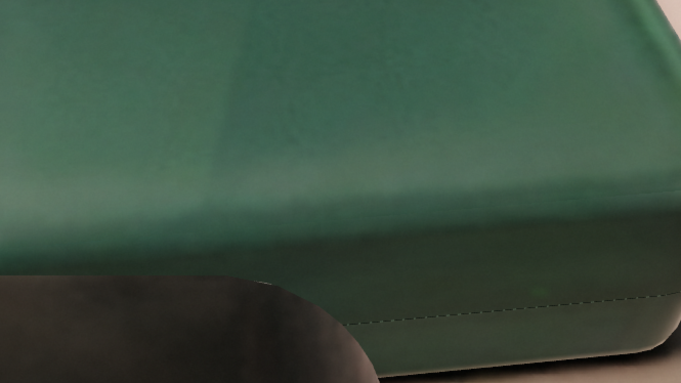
What's the z-distance of the spot at pixel [275, 90] from the camera? Round it. Spell it out.
Answer: nine centimetres
the camera and the spot at pixel [639, 214] less than 20 centimetres apart?
Answer: yes
Depth reading at the spot at pixel [433, 12]? Round it. Spell it out.
Answer: ten centimetres
How far does the spot at pixel [566, 326] lie from the point of view of this shot? Round it. Spell it out.
Answer: ten centimetres
